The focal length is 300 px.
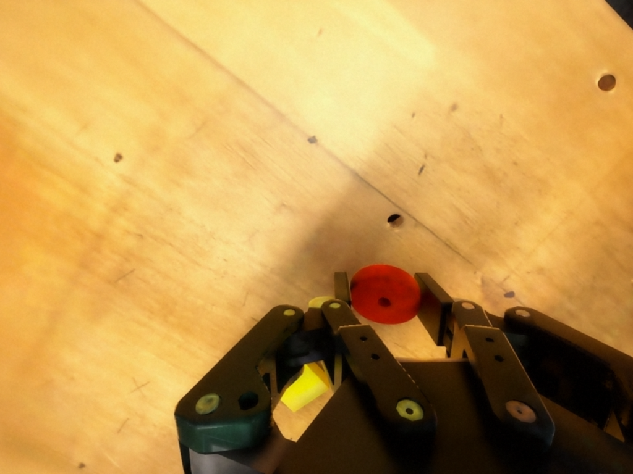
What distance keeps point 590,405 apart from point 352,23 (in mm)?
189

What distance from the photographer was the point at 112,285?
0.640 feet

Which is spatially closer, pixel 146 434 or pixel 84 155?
pixel 84 155

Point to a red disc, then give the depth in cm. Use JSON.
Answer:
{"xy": [380, 303], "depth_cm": 15.6}

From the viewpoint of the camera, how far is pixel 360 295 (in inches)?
6.09

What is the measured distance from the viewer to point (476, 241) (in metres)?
0.185

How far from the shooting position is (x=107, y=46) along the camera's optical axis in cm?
16.0

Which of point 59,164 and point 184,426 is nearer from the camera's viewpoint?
point 184,426

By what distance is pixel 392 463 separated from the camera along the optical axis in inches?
2.42

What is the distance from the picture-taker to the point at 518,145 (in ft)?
0.558

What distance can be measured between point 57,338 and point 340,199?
215 mm

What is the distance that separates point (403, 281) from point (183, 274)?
13.6 centimetres

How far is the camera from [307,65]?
161mm

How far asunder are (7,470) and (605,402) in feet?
1.268

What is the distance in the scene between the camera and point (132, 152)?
0.174 m

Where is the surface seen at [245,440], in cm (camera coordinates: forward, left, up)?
(7.0, 1.7, -4.8)

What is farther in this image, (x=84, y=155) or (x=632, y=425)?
(x=84, y=155)

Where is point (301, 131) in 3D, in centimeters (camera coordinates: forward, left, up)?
(16.9, 0.9, 6.0)
